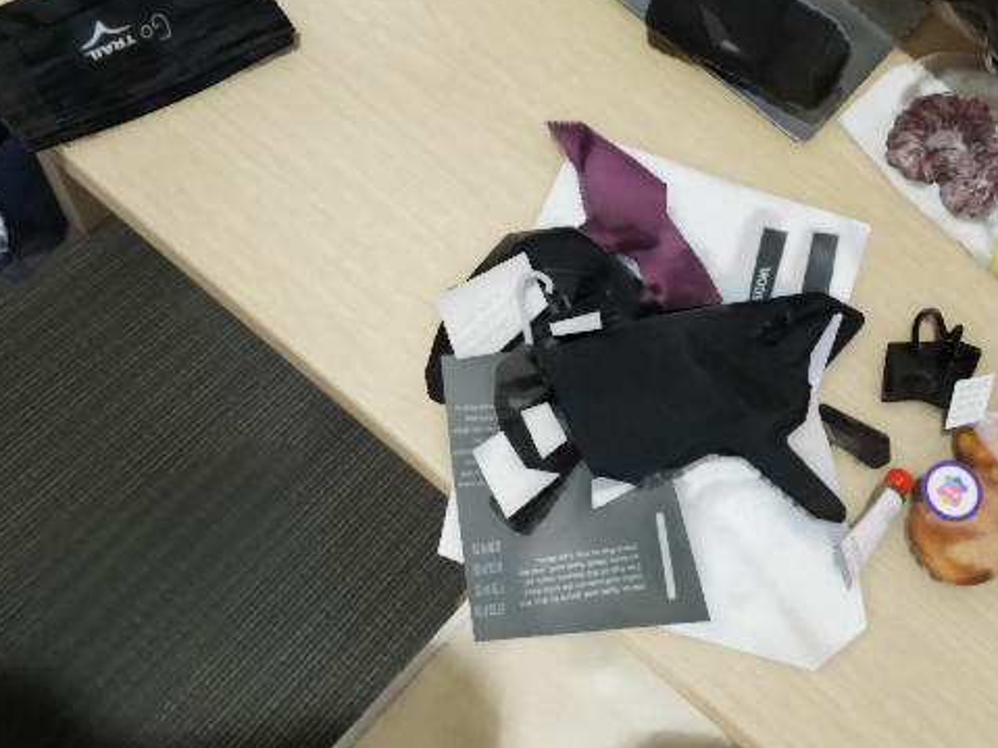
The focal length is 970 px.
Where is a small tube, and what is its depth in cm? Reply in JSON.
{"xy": [888, 507], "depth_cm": 57.5}
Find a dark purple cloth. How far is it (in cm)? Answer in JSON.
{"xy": [674, 265], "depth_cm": 59.8}
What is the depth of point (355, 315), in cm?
56.2
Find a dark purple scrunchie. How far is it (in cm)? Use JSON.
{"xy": [926, 113], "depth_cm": 71.9}
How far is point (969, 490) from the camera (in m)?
0.562
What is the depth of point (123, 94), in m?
0.569
